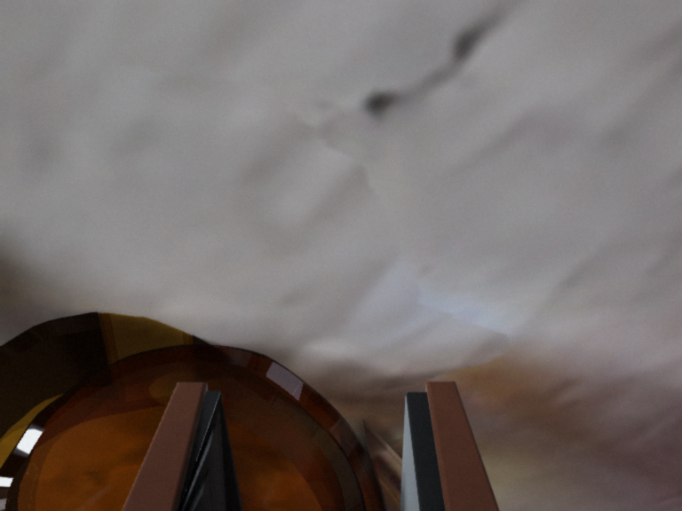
Wrist-cam up/down from the gripper axis toward point (400, 487): Down.
hand-cam up/down offset from the gripper's centerline to point (384, 487): 6.4cm down.
claw tip to point (375, 454) distance: 7.8cm.
forward reach from the fingertips to point (400, 487): 6.5cm.
